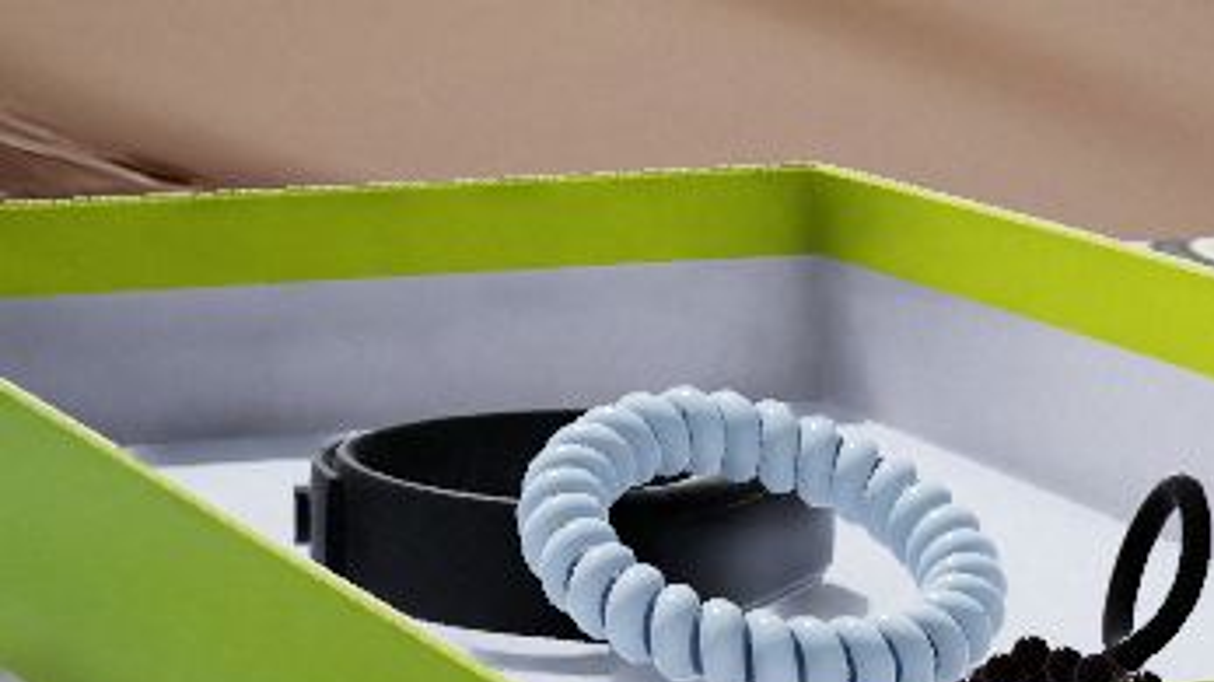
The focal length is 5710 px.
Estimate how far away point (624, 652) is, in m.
0.587
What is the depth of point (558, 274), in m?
0.753
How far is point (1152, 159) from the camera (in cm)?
140.6
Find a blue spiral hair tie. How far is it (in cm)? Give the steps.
Pixel: (904, 655)
Opposite edges: (521, 499), (1003, 603)
Size in pixels = √((1003 - 521)² + (603 - 499)²) = 493 px
Physical size ≈ 5.2 cm
Depth = focal length × physical size / size in pixels = 5710 × 5.2 / 493 = 60.2 cm
